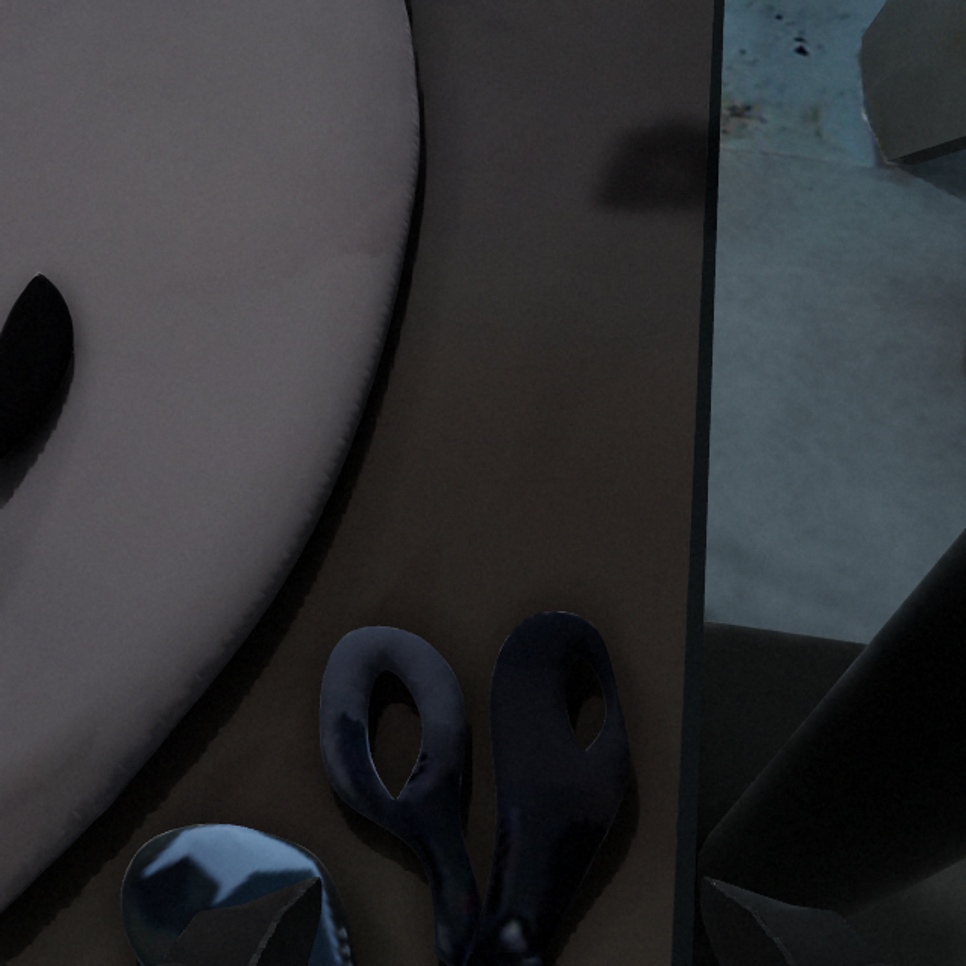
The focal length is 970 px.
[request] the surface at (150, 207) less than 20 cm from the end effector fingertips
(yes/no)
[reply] No
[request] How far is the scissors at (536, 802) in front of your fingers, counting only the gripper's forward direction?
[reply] 9.3 cm more.
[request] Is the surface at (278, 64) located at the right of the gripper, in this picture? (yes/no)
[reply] No
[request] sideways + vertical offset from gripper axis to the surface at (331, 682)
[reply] That's 5.1 cm left and 2.1 cm up.
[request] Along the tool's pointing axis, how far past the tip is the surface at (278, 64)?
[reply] Roughly 25.0 cm.
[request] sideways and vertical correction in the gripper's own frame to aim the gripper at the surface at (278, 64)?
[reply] Move the gripper 9.9 cm left and 28.0 cm up.
